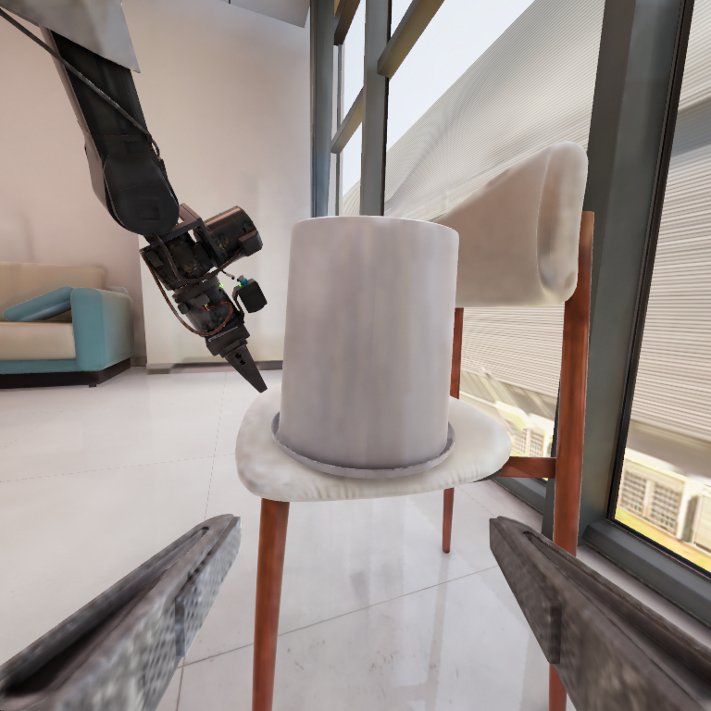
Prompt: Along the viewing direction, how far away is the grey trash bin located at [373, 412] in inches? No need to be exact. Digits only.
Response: 12

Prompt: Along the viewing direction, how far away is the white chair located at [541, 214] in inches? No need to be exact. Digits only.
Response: 12

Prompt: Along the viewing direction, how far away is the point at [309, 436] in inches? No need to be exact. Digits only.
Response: 13

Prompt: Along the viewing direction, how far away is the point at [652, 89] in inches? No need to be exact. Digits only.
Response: 27

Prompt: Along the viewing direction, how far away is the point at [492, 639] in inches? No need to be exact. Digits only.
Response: 23

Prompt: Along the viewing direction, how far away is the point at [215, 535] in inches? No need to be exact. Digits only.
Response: 3

